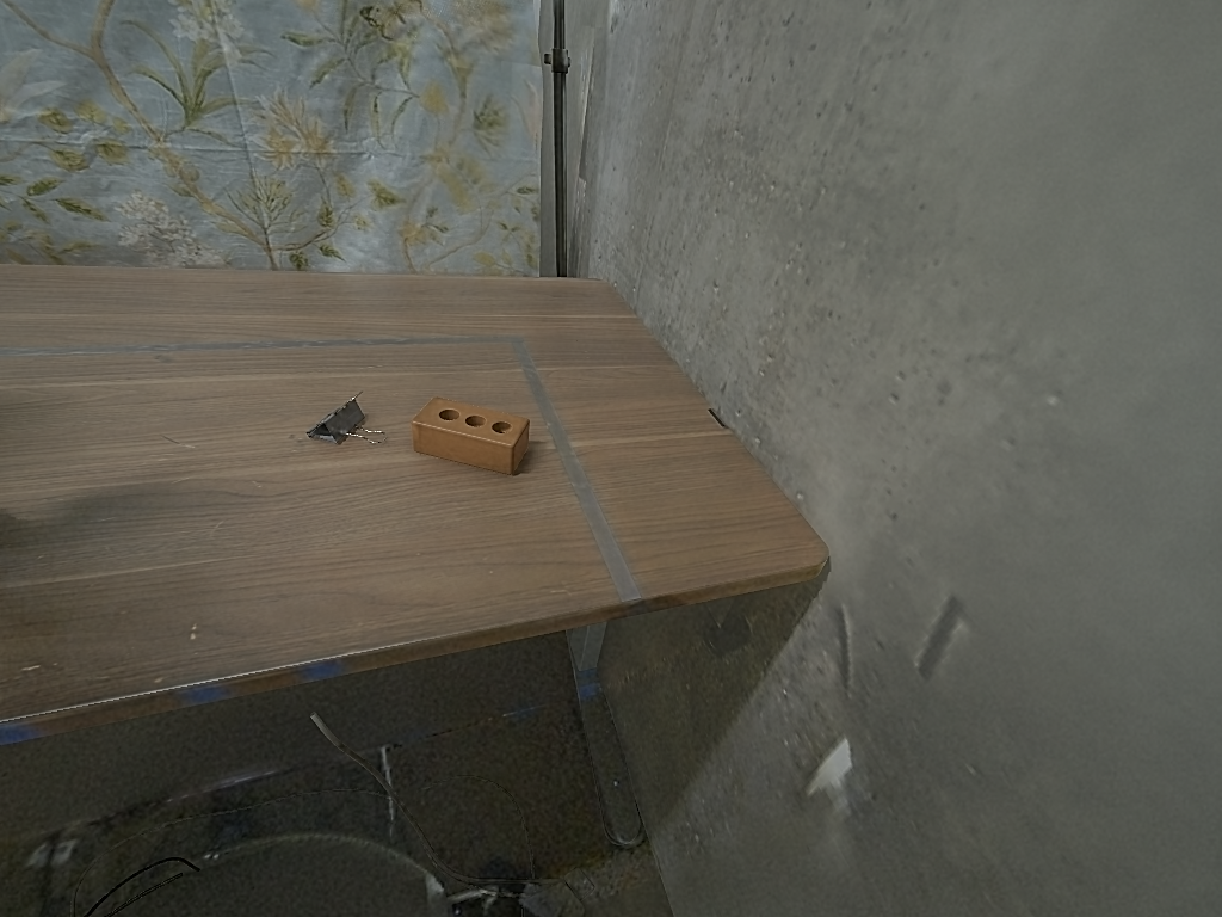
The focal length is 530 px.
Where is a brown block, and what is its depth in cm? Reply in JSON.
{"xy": [430, 432], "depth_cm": 54.1}
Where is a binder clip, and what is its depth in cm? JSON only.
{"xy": [347, 420], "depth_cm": 56.8}
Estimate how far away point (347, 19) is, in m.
0.724
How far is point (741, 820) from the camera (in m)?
0.735
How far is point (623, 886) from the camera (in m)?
1.010
